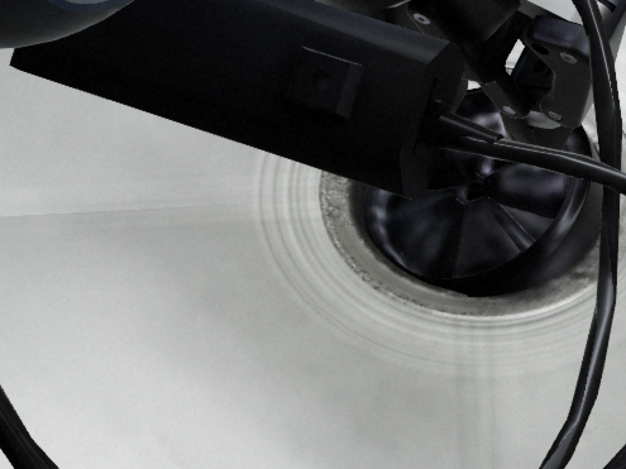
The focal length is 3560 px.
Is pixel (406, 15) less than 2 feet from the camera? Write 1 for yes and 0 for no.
0
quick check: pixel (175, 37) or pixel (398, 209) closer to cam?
pixel (175, 37)
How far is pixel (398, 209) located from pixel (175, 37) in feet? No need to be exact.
1 foot
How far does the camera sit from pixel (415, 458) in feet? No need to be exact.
4 feet
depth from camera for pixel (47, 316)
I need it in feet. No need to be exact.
4 feet
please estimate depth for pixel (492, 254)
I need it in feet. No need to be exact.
4 feet
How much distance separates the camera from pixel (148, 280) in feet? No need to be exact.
4 feet
